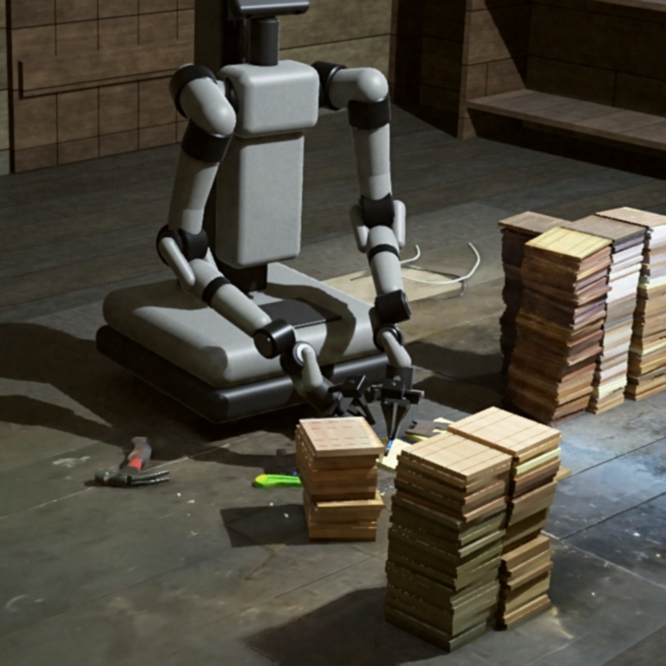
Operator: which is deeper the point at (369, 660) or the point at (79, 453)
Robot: the point at (79, 453)
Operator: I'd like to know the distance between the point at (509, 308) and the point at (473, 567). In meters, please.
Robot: approx. 1.19 meters
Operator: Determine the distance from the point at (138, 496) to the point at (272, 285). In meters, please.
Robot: approx. 0.73 meters
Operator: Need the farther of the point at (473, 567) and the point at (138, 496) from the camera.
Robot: the point at (138, 496)
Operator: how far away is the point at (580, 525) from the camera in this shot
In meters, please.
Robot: approx. 3.03 meters
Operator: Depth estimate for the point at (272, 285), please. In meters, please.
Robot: approx. 3.63 meters
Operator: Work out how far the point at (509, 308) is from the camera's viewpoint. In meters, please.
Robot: approx. 3.66 meters
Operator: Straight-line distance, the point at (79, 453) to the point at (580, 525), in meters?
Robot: approx. 0.98 meters
